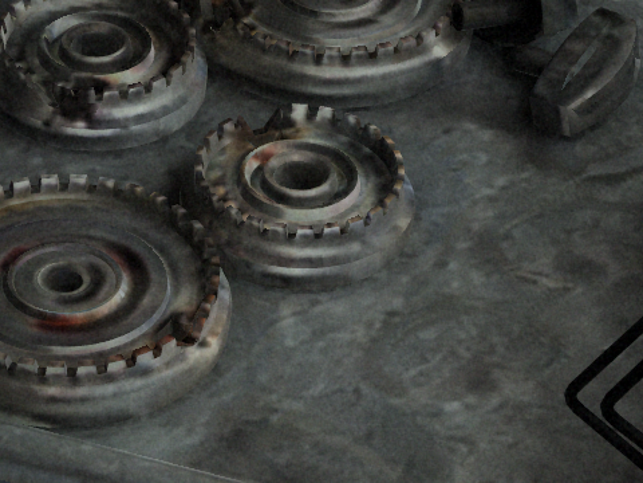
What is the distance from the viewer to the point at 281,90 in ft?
3.43

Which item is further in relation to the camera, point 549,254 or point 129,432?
point 549,254

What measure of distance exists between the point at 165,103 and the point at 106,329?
0.388ft

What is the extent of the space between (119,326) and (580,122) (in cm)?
18.5

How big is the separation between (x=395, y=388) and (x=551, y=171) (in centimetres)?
12.0

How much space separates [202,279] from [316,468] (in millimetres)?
75

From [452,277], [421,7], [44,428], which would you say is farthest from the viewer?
[421,7]

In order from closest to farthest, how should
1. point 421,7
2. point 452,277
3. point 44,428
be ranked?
point 44,428, point 452,277, point 421,7

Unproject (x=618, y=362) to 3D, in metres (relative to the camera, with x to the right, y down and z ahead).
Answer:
(0.087, 0.035, 0.955)

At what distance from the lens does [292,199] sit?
3.226 ft

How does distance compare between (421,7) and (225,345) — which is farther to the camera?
(421,7)

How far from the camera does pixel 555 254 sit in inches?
39.16

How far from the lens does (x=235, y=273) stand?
976mm

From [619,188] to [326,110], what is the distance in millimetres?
96

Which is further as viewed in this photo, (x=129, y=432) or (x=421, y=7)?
(x=421, y=7)

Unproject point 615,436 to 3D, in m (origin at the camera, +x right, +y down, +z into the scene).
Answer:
(0.082, 0.054, 0.906)

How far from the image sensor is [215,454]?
3.003ft

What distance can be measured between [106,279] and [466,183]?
0.435ft

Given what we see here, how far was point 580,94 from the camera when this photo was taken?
3.388ft

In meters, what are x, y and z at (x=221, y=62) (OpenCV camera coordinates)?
(-0.032, -0.058, 1.053)

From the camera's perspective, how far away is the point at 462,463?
91.7 centimetres

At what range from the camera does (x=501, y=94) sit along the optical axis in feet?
3.48

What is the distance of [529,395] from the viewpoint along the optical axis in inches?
37.08
